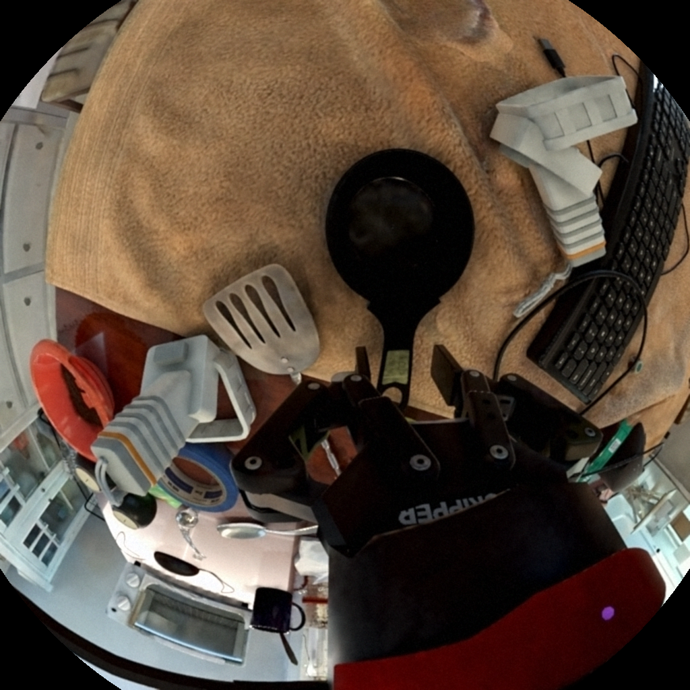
Q: For this image, is the camera closer to the green strip at <593, 467> or not, when compared with the toaster oven at <182, 610>? Yes or no?
A: Yes
Q: How far away from the viewer does the spot at pixel <217, 98> sit? Reply in plain English.
A: The distance between the lens and the spot at pixel <217, 98> is 131 millimetres.
Q: What's the depth of the red bowl at <60, 379> in this frame? Reply in plain English.
A: In this image, the depth of the red bowl at <60, 379> is roughly 209 millimetres.
Q: Compute the norm of the vector from the metal spatula at <292, 356> to the spot at pixel <87, 153>. Reply in plain English.
A: Taking depth into account, the metal spatula at <292, 356> and the spot at pixel <87, 153> are 266 millimetres apart.
Q: Is the small black pan at <413, 249> further away from the camera than the metal spatula at <292, 356>? Yes or no?
A: No
